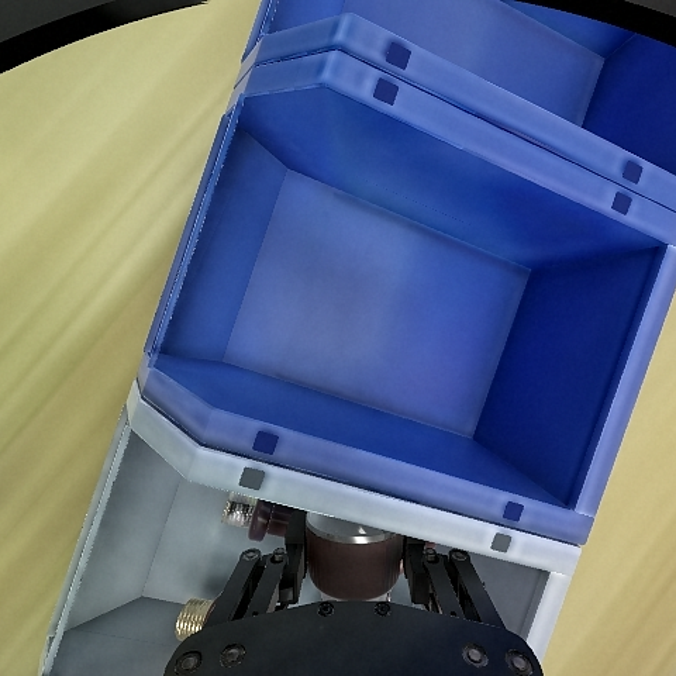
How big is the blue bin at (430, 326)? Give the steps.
Physical span ~ 17.2 cm
Opposite edges: (187, 217), (643, 378)
Span in pixels = sqrt((643 - 187)**2 + (378 - 217)**2) = 484 px
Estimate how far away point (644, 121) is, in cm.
15.7
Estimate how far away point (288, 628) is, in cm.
9.6
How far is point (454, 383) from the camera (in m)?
0.199
